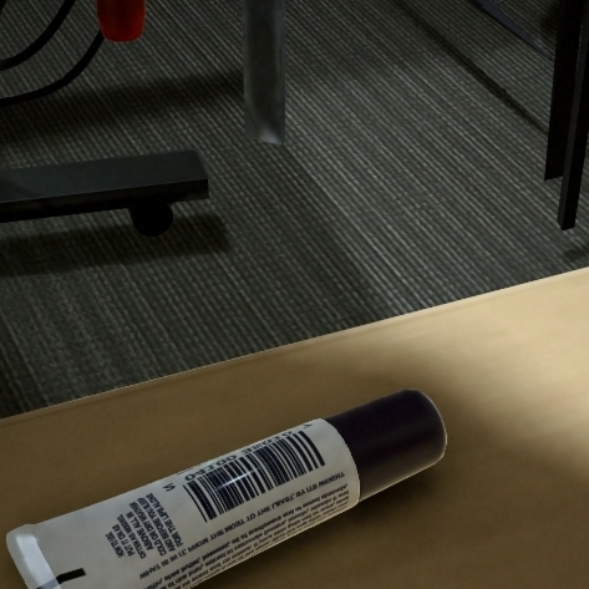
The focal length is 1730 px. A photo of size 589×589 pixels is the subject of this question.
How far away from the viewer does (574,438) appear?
0.347 meters

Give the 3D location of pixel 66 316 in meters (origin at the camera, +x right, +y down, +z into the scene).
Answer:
(-0.227, 0.022, 1.719)

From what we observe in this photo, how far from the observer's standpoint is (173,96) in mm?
2103

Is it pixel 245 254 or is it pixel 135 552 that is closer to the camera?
pixel 135 552

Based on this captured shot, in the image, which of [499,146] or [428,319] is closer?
[428,319]

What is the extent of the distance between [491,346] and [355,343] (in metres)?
0.029

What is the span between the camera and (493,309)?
385mm

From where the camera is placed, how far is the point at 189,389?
0.362 m

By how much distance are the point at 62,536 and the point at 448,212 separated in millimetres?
1580

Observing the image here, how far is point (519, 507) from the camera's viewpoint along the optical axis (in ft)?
1.083

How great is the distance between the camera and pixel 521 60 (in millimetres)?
2170

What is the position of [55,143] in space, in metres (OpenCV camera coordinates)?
(-0.277, -0.175, 2.010)

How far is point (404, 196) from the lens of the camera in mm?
1902

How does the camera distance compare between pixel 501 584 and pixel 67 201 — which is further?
pixel 67 201

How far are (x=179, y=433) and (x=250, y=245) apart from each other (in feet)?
4.837

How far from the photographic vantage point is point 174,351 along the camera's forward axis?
65.64 inches

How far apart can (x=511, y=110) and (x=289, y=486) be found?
1786 millimetres
